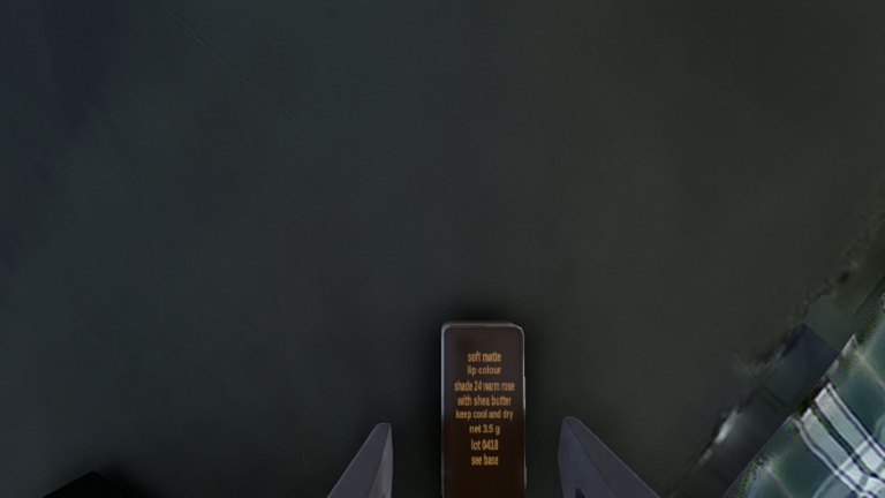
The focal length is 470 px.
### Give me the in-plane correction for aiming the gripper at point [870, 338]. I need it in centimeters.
right by 10.4 and up by 1.8

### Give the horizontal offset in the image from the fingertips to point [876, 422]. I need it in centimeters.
right by 10.4

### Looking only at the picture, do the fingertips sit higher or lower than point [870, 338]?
lower

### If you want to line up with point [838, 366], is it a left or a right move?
right

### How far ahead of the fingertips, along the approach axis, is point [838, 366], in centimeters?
1.2

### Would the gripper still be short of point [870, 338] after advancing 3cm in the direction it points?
no

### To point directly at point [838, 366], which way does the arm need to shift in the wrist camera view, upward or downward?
up

